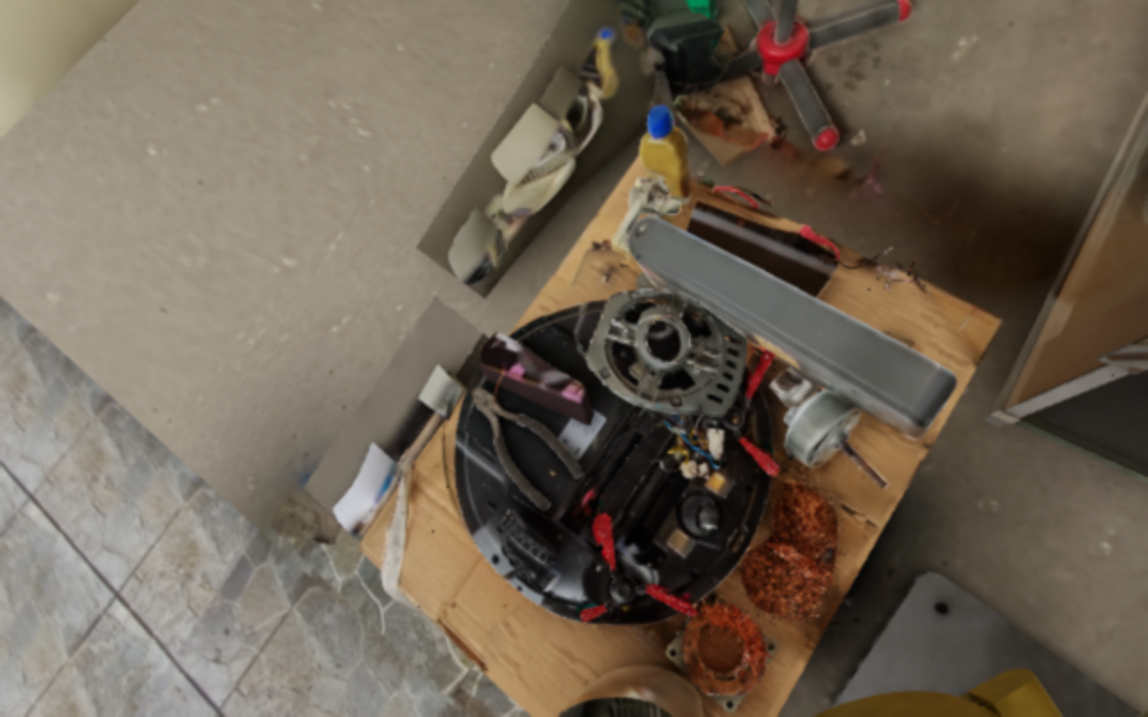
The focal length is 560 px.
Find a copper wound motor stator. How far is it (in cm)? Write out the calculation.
Position in the image: (754, 639)
Edges: (694, 685), (748, 618)
Span in pixels = √((748 - 694)² + (685 - 618)²) = 86 px
Real span ≈ 7.7 cm
Distance = focal length · real span / span in pixels = 560 · 7.7 / 86 = 50.1 cm
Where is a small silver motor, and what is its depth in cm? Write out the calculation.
Position in the image: (808, 411)
Edges: (810, 467), (847, 401)
Span in pixels = √((847 - 810)² + (467 - 401)²) = 76 px
Real span ≈ 7.3 cm
Distance = focal length · real span / span in pixels = 560 · 7.3 / 76 = 53.8 cm
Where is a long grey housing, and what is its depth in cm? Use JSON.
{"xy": [913, 407], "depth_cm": 45.0}
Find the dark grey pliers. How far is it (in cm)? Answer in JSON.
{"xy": [481, 404], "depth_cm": 59.9}
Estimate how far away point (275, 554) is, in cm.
125.6
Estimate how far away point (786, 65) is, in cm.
122.0
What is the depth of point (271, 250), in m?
1.43
